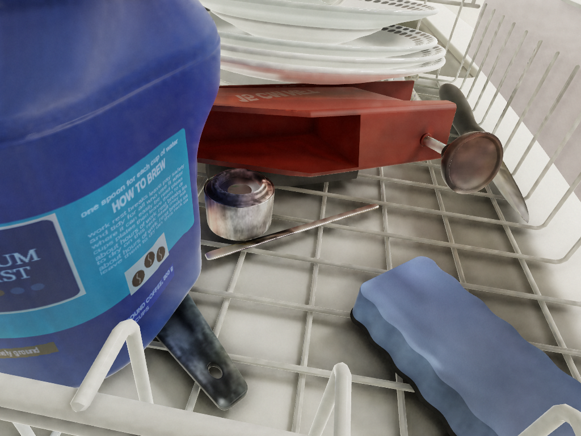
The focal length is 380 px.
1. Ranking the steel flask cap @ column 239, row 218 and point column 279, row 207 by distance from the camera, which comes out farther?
point column 279, row 207
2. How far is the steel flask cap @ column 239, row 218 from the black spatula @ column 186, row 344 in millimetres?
about 74 millimetres
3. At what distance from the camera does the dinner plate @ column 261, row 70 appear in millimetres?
about 248 millimetres
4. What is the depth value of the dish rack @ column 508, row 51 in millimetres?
about 405 millimetres
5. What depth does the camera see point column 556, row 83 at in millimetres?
about 311 millimetres
